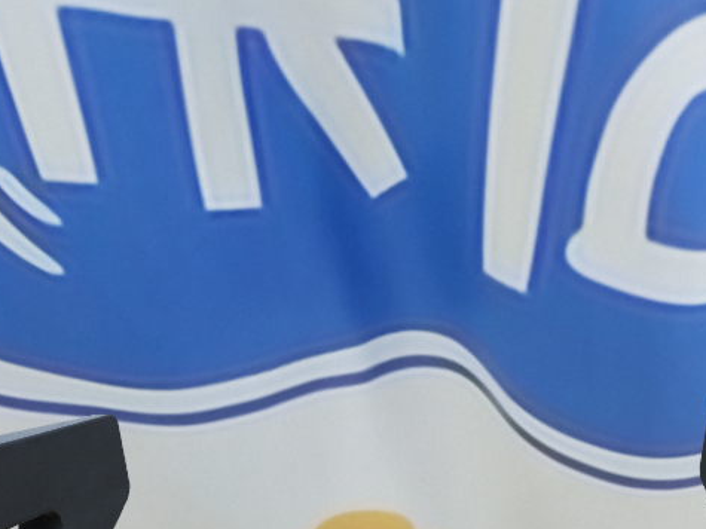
Q: I want to know how far the spot at pixel x=103, y=483 is from the camera. Measure in cm. Return JSON.
A: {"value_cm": 8.2}
Q: Please tell me the depth of the spot at pixel x=118, y=436 as seen from the camera. Measure in cm. Return JSON.
A: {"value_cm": 8.5}
Q: How far is the spot at pixel x=82, y=419 from where the picture was taken? Measure in cm. Return JSON.
A: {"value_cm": 8.0}
Q: Taking 5.5 centimetres as the threshold, is the spot at pixel x=78, y=448 beyond it from the camera? Return JSON.
A: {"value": true}
Q: Camera distance of the spot at pixel x=103, y=474? Measure in cm. Return JSON.
A: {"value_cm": 8.2}
Q: From the camera's point of view, is the spot at pixel x=40, y=516 more than 3.7 centimetres away? Return JSON.
A: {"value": true}
Q: depth from camera for the spot at pixel x=81, y=514
Measure in cm. Return JSON.
A: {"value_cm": 7.7}
